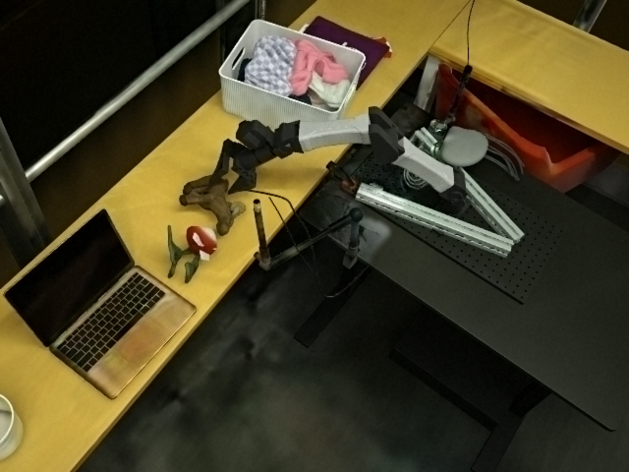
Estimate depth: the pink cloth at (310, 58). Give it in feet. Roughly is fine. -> 7
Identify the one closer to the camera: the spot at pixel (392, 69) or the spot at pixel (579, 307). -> spot at pixel (579, 307)
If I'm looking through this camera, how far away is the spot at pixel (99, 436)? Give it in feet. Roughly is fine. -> 5
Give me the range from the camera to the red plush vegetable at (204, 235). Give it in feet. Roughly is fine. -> 6
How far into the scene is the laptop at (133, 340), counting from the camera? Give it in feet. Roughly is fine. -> 5
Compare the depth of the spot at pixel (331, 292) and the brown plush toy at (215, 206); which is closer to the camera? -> brown plush toy at (215, 206)
